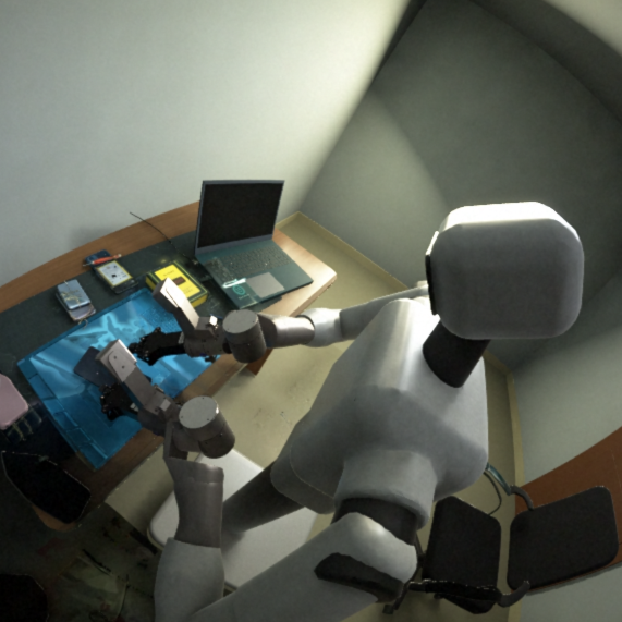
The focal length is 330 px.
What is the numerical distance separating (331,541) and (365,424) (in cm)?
11.9

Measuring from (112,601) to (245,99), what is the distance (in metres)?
1.758

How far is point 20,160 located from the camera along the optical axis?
0.487 m

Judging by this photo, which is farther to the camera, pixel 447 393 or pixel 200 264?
pixel 200 264

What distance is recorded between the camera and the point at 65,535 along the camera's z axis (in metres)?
0.541

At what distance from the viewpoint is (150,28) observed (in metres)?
0.544

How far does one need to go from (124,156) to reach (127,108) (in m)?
0.164

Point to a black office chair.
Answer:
(550,544)

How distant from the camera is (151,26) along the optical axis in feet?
1.773

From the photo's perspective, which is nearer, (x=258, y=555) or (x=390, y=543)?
(x=390, y=543)

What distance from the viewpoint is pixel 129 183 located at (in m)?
0.918

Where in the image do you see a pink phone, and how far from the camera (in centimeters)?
[4,403], 40.9 centimeters

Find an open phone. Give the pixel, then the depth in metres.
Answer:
[106,275], 0.751 metres

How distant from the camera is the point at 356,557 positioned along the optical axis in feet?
0.683

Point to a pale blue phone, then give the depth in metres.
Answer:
[78,301], 0.649 metres

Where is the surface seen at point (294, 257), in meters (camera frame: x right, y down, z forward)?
(-0.062, -0.204, 1.244)

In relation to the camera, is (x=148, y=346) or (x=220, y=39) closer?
(x=148, y=346)

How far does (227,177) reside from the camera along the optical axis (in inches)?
59.24

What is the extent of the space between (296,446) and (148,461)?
43.93 inches

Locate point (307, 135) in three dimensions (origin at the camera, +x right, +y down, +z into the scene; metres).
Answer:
(-0.023, -1.202, 2.039)

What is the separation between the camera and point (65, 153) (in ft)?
1.986

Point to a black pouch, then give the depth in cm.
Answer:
(57, 492), 38.4 cm
